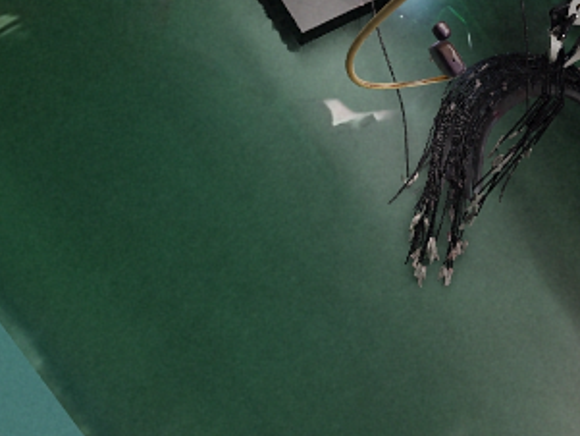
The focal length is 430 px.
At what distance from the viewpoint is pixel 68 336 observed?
749 mm

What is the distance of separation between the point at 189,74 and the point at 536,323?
743 mm

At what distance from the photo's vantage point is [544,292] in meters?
0.754

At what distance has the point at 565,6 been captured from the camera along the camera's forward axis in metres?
0.480

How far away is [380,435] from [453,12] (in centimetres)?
75.2

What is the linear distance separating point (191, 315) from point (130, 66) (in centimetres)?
39.1

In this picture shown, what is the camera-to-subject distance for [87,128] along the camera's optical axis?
2.447ft

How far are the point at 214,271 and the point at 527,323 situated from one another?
54.2cm

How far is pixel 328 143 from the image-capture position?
2.460 ft

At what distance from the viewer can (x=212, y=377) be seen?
750 millimetres

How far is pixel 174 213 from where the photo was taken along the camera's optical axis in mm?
748

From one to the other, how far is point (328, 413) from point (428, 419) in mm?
164

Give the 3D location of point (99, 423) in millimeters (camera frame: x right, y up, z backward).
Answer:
(-222, -251, -749)

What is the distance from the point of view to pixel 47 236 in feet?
2.451

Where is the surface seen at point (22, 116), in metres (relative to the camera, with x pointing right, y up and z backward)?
(-0.359, 0.163, -0.745)

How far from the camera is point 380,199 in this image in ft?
2.464

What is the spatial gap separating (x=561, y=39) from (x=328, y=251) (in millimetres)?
493

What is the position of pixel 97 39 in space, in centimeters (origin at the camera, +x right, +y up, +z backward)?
(-28.0, 28.9, -74.5)
